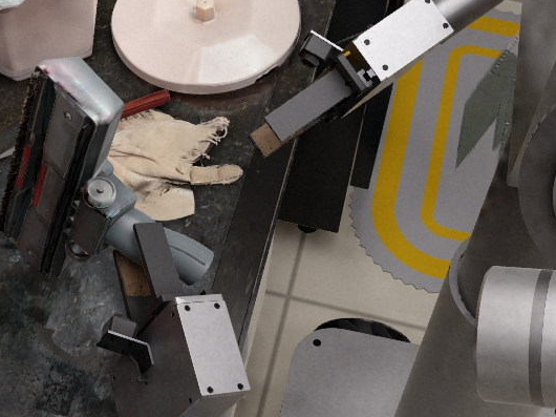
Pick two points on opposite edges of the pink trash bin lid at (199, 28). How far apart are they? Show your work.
Actual size ≈ 22.2 cm
Edge pixels: (111, 28), (301, 28)
Size in the image = 301 - 111 = 190 px
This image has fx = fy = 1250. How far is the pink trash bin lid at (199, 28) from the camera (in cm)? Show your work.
Distance from the camera = focal length * actual size / size in the image = 1250 * 22.2 / 190 = 146.1 cm
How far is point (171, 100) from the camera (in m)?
1.424
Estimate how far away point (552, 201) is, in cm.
84.6
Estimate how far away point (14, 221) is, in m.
1.168
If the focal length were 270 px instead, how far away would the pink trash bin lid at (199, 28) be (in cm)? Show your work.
Distance from the camera = focal length * actual size / size in the image = 270 * 22.2 / 190 = 31.5 cm
